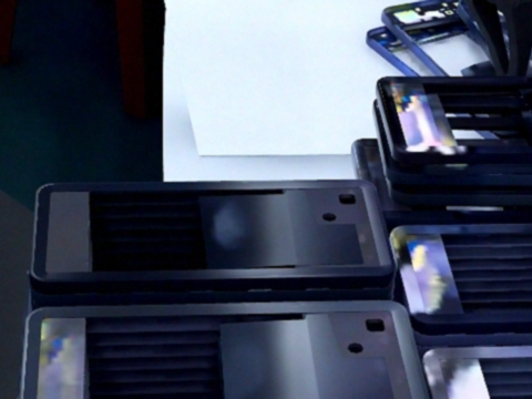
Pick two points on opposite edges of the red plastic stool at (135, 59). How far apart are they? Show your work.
True size ~ 6.2 cm
Edge pixels: (120, 59), (160, 59)
Apparent size = 160 - 120 = 40 px
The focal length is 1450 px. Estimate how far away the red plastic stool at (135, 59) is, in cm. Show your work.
Depth = focal length * true size / apparent size = 1450 * 6.2 / 40 = 224.8 cm
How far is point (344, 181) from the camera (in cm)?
71.0
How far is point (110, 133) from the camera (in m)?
2.23
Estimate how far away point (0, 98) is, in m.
2.30
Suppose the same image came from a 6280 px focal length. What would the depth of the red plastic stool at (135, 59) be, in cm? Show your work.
Depth = focal length * true size / apparent size = 6280 * 6.2 / 40 = 973.4 cm
